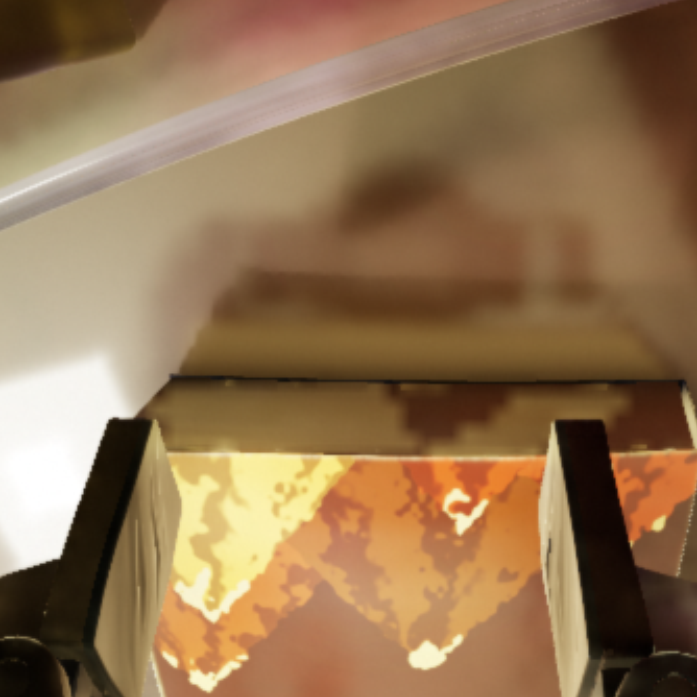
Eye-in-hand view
[request] Check whether the distance from the camera to point (572, 391) is below 9.2 cm. Yes or no?
[reply] no
[request] How far does the camera sit from point (675, 243)? Use cm.
[reply] Point (675, 243) sits about 14.7 cm away.
[request] What's the distance from my viewpoint to point (602, 416)? Use cm.
[reply] The camera is 14.6 cm from point (602, 416).
[request] Range to point (418, 629)? Use cm.
[reply] Looks like 15.3 cm.
[request] I want to know how far point (551, 334) is from the camera. Use cm.
[reply] The depth is 15.7 cm.
[request] Distance of point (218, 564) from the lens? Use cm.
[reply] Somewhere near 14.9 cm.
